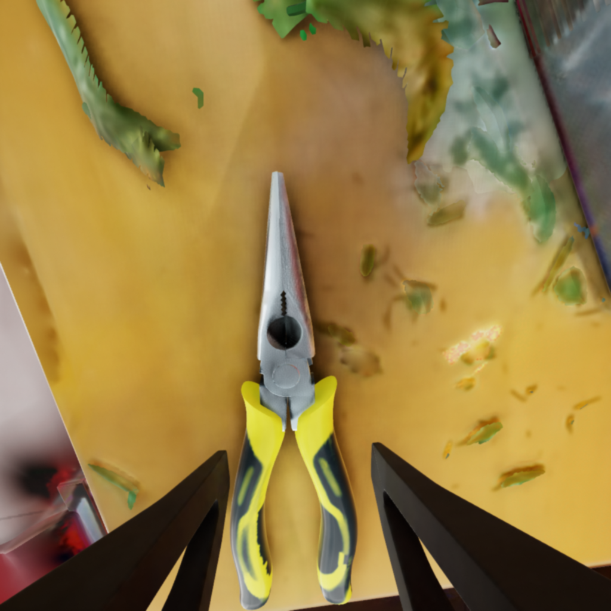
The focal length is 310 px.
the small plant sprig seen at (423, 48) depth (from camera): 6.5 cm.
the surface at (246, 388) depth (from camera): 10.4 cm.
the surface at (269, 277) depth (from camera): 9.1 cm.
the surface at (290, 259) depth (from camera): 9.0 cm.
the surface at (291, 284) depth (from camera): 9.1 cm.
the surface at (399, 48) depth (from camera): 6.8 cm.
